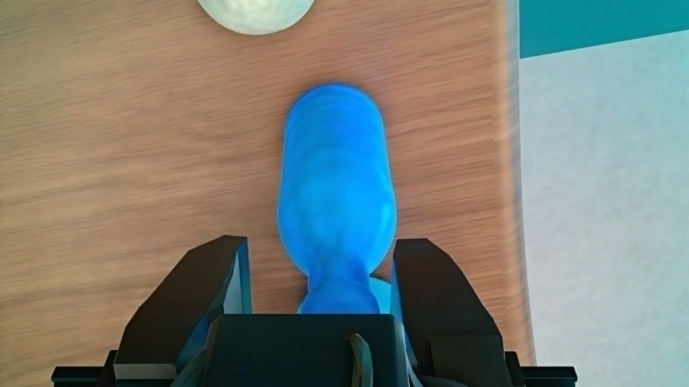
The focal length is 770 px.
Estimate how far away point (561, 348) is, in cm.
122.6
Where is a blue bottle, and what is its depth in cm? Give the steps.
Pixel: (336, 134)
Endpoints: (278, 198), (394, 198)
Apparent size = 394 - 278 = 116 px
Real size: about 3.1 cm
Depth = focal length * real size / apparent size = 770 * 3.1 / 116 = 20.6 cm
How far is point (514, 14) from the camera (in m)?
0.25
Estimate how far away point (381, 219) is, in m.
0.20
